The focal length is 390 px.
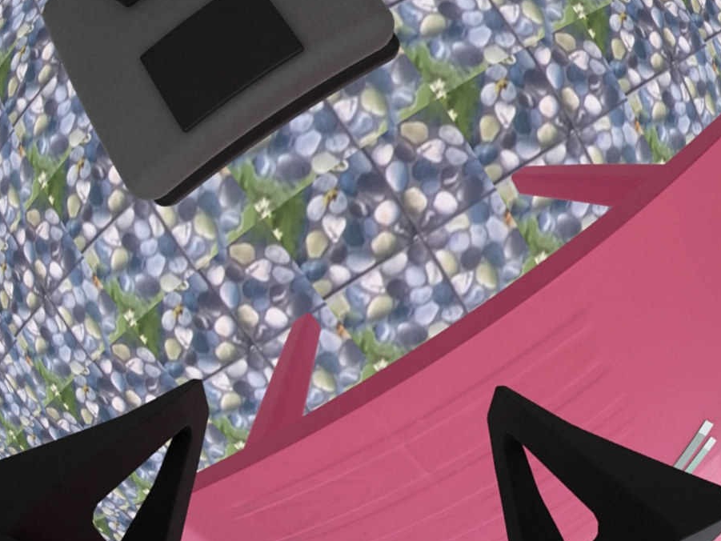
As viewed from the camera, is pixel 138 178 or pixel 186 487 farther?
pixel 138 178

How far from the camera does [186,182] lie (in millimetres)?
578

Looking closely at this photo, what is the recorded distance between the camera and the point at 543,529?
8.0 cm

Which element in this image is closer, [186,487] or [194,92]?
[186,487]

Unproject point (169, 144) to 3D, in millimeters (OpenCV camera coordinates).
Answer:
(-265, -177, 478)

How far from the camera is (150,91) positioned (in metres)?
0.46

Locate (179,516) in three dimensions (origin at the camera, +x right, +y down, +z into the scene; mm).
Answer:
(-49, 67, 83)

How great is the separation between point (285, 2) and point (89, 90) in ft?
1.07

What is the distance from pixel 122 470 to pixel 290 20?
53.8cm

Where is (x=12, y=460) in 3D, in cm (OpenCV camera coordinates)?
(-6.2, 3.4, 4.4)

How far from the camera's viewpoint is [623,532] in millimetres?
45

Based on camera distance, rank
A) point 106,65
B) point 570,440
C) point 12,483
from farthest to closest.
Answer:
1. point 106,65
2. point 570,440
3. point 12,483

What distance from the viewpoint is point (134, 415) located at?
74 millimetres

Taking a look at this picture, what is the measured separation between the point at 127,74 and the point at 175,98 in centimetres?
10.2

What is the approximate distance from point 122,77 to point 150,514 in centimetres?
59.0

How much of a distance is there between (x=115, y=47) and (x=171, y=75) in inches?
4.99

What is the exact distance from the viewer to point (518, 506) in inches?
3.36

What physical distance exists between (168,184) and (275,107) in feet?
0.63

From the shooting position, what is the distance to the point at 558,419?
80 millimetres

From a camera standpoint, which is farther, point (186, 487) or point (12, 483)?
point (186, 487)

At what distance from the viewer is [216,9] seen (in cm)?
42.8

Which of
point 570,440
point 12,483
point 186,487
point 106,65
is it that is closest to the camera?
point 12,483

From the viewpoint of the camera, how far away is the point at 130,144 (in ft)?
1.56
